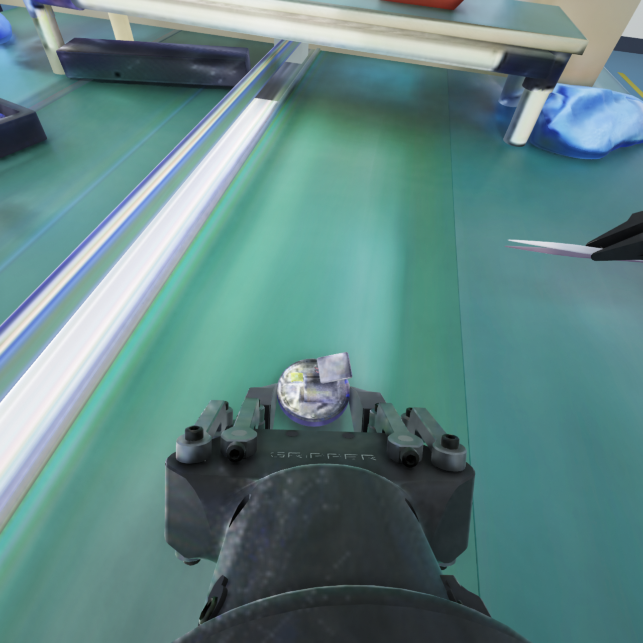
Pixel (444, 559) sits eleven centimetres from the camera.
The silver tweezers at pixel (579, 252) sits twenty-nine centimetres from the camera.
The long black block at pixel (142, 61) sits fifty-four centimetres from the camera.
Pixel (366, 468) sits twelve centimetres from the camera.
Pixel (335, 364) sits twenty-two centimetres from the camera.
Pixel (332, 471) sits nine centimetres from the camera.
